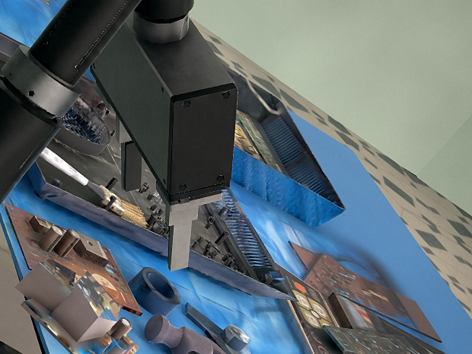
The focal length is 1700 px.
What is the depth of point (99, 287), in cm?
152.5
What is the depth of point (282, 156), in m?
2.341
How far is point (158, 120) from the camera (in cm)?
108.8
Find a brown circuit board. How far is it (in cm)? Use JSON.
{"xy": [329, 280], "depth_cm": 207.4}
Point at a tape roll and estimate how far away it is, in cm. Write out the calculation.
Position in the image: (151, 295)
Edge pixels: (136, 274), (172, 310)
Size in pixels = sqrt((172 - 136)**2 + (310 - 274)**2) = 51 px
True size ~ 4.9 cm
Depth = focal length * true size / size in pixels = 1700 * 4.9 / 51 = 163.3 cm
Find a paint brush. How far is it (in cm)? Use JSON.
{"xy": [125, 207], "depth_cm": 173.1}
